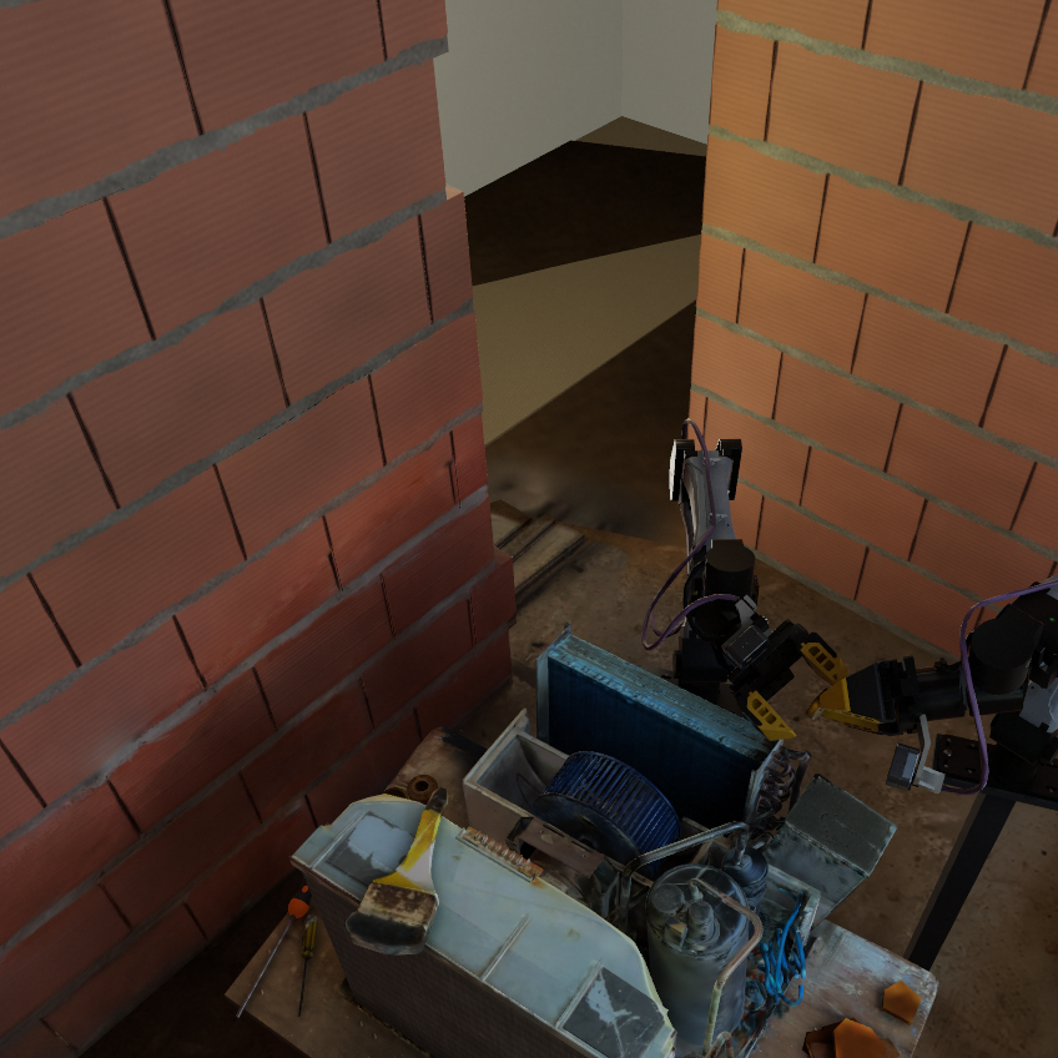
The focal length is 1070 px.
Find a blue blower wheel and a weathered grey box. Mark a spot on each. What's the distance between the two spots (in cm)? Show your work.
Blue blower wheel: at (626, 830), depth: about 125.7 cm
Weathered grey box: at (830, 825), depth: about 121.1 cm
Gap in the image plane: about 22.7 cm
Depth gap = 125.7 - 121.1 = 4.6 cm
Straight-line distance = sqrt(gap in the image plane^2 + depth gap^2) = sqrt(22.7^2 + 4.6^2) = 23.2 cm
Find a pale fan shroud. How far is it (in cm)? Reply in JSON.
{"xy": [535, 1008], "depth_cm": 99.0}
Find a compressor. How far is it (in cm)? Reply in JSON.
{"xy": [700, 1003], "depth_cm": 119.9}
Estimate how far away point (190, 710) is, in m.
1.780
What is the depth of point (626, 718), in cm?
139.2
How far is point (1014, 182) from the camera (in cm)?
182.9
